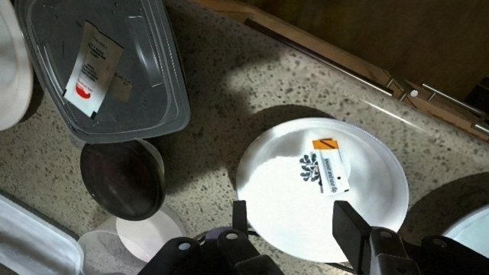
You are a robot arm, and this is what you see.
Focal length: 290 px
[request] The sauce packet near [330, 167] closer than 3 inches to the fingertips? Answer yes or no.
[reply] no
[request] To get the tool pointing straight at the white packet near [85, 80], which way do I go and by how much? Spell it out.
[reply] seven inches left and three inches up
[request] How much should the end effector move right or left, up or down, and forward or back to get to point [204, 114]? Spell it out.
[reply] three inches left, two inches up and seven inches forward
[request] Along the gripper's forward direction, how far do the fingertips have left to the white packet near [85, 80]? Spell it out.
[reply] five inches
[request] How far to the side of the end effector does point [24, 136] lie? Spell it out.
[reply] fourteen inches left
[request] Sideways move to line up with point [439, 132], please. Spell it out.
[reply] six inches right
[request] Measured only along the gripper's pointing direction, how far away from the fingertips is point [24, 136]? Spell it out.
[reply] eleven inches
